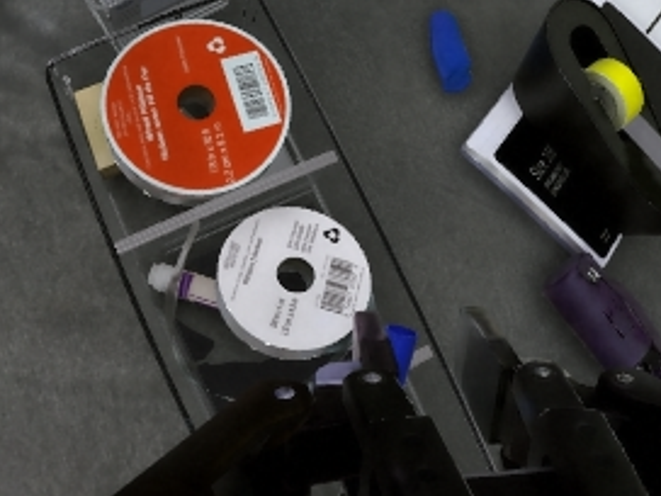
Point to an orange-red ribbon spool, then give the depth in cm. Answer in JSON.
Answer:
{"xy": [212, 149], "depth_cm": 30.3}

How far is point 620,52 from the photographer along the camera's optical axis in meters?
0.337

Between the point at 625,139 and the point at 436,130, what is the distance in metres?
0.125

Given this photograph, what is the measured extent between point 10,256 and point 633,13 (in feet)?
1.615

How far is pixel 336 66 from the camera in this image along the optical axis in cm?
38.0

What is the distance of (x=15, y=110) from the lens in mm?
338

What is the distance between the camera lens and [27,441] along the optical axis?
303 mm

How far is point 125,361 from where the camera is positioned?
32.1 cm

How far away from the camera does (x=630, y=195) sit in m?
0.339

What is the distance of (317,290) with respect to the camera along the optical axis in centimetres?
31.5

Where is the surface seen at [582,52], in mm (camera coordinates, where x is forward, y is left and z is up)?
(350, -159, 123)

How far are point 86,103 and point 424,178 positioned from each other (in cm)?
20.7

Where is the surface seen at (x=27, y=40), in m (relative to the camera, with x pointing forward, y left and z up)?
(0.345, 0.194, 0.135)

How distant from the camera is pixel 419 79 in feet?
1.277

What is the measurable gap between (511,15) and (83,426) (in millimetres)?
397
